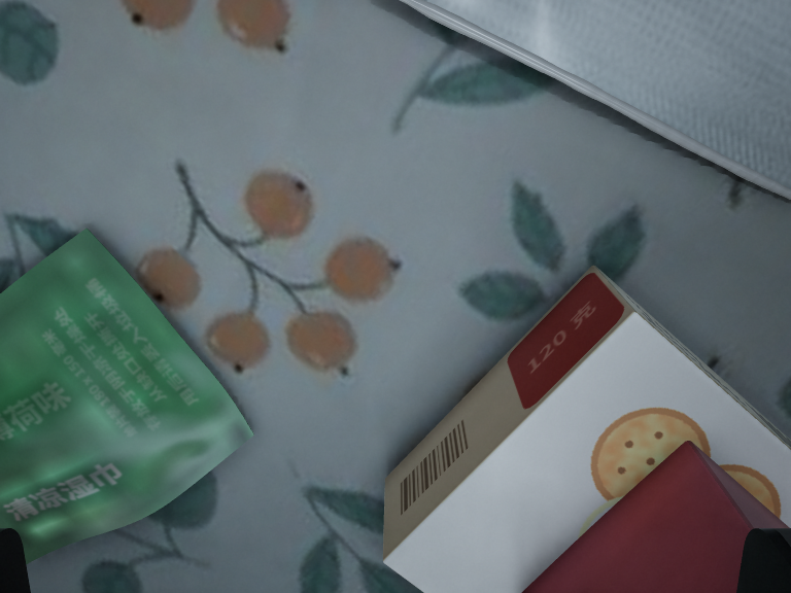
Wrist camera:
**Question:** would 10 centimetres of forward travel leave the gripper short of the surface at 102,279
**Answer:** Yes

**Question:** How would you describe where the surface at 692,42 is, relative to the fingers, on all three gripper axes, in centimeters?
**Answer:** Right 8.4 centimetres, up 6.2 centimetres, forward 14.8 centimetres

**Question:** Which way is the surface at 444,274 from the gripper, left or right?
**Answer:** Right

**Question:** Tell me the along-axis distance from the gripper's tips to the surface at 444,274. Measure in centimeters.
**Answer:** 15.1 centimetres

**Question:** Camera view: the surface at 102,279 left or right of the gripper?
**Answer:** Left

